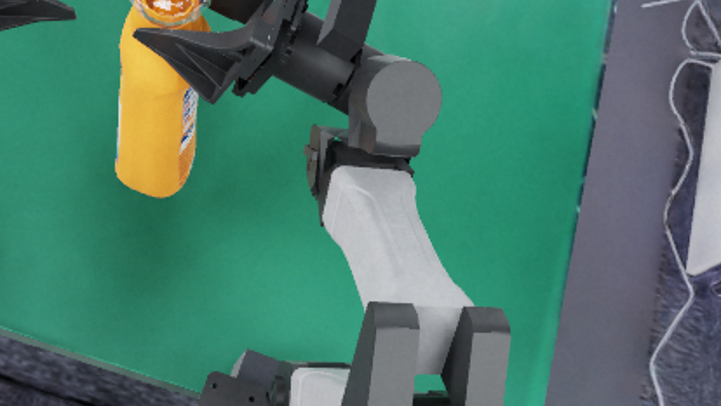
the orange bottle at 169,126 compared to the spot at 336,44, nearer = the spot at 336,44
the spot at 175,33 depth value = 0.742 m
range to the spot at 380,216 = 0.706 m
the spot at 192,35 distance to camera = 0.737 m
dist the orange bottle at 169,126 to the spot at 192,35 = 0.136 m
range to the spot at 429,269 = 0.656 m
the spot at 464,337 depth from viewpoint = 0.618 m
